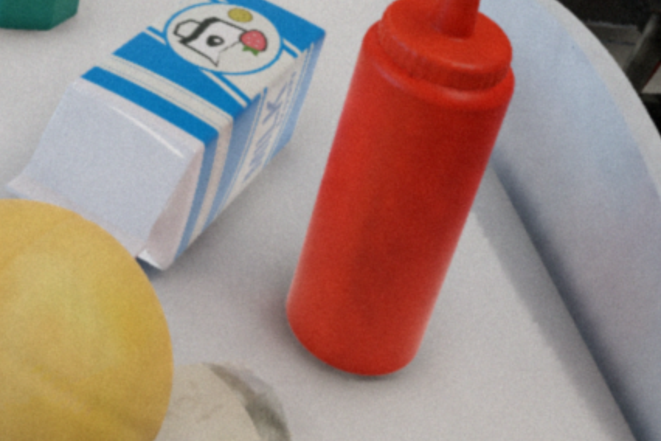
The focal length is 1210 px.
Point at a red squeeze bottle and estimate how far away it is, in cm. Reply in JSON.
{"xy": [407, 83], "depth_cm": 25.3}
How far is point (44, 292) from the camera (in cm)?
21.4
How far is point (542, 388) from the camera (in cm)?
31.3
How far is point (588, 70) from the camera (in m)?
0.342
